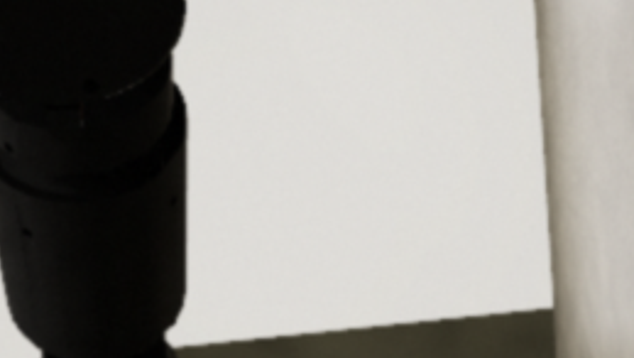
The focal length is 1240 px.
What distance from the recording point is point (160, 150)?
0.38 meters

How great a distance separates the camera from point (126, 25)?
27.7cm

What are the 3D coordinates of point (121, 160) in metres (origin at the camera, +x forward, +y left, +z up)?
(0.358, 0.057, 0.005)

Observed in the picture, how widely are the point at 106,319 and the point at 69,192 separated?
62 mm

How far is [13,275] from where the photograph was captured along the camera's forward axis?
1.323 ft

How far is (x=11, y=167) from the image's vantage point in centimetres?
36.7

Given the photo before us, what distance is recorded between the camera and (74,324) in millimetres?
409

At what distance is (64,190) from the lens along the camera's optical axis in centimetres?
36.4

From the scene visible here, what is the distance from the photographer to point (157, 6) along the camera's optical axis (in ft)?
0.90

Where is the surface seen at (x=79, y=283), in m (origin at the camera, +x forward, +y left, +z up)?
(0.390, 0.076, -0.033)

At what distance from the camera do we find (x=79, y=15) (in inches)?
10.75

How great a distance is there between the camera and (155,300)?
41.6 centimetres

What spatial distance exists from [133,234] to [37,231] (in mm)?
29

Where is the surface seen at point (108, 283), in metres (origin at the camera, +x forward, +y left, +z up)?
(0.393, 0.067, -0.033)
